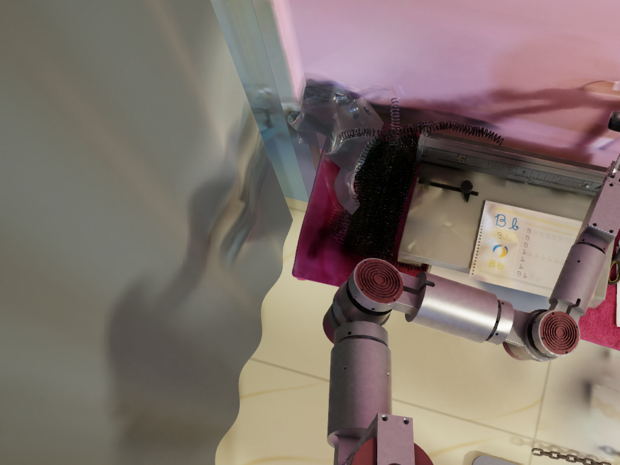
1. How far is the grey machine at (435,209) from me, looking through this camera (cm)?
About 133.4 cm.
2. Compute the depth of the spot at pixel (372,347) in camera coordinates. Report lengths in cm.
About 96.0 cm.
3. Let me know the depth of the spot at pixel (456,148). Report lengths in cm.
About 128.7 cm.
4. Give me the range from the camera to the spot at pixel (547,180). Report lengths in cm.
About 128.8 cm.
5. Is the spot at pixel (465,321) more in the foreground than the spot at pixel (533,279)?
Yes.
